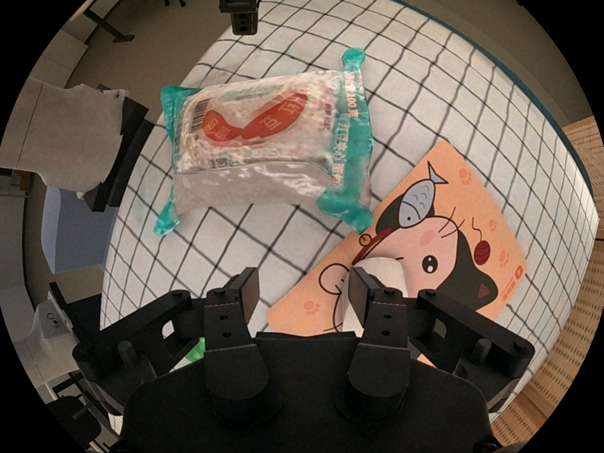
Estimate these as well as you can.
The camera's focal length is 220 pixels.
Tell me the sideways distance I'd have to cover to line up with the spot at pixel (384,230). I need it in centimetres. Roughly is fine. 7 cm right.
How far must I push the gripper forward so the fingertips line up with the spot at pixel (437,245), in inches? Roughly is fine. The spot at pixel (437,245): 2 in.
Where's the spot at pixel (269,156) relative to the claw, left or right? Left, no doubt.
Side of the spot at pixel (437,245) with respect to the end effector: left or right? Right, as far as I can tell.
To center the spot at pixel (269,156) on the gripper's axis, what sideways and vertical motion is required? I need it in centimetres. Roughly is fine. Move 3 cm left and 8 cm up.
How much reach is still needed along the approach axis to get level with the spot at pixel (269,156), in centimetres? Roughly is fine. Close to 4 cm.
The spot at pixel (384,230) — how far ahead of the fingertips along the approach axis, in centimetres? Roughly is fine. 6 cm.
